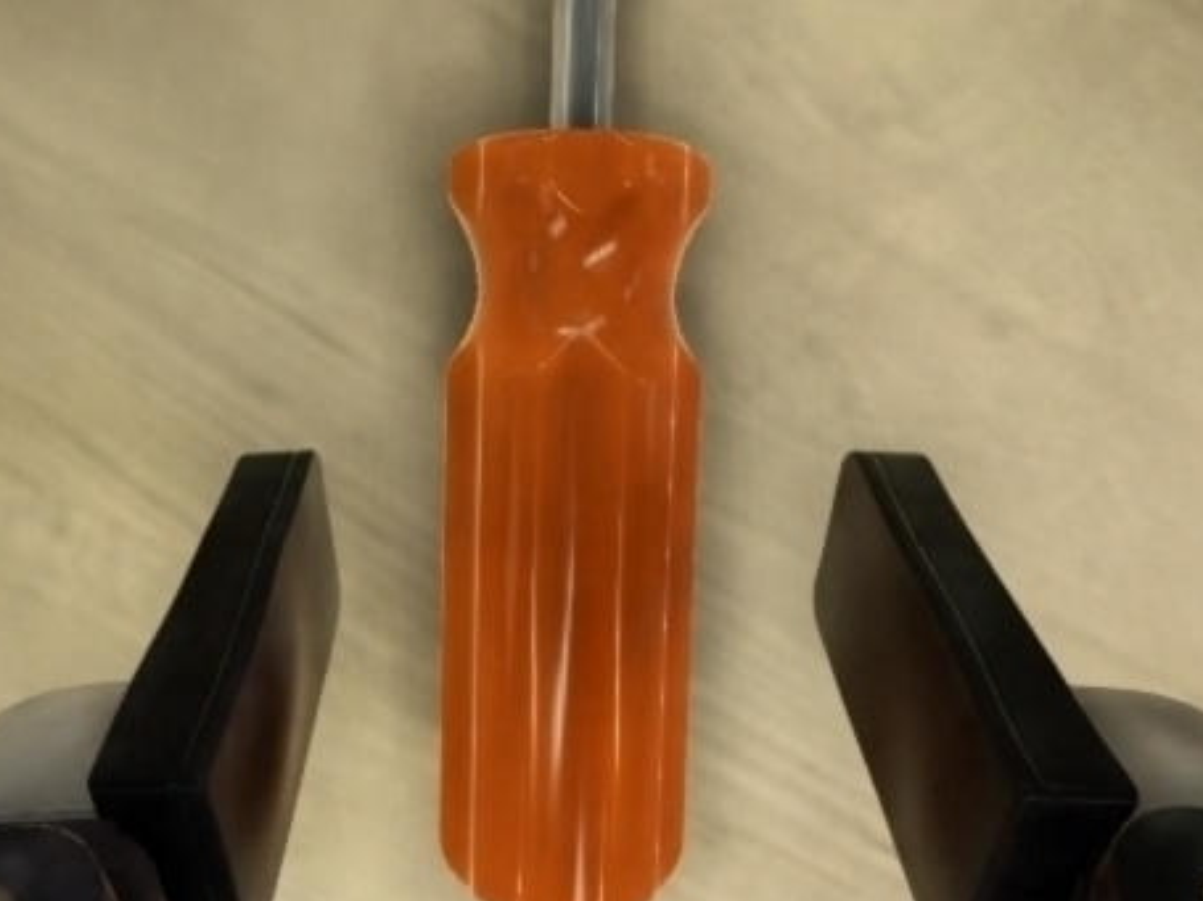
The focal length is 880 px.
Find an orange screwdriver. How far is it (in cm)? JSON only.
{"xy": [535, 503], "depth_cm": 9.0}
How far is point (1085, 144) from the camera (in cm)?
11.5
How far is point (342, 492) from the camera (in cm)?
12.3
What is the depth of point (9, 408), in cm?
12.0
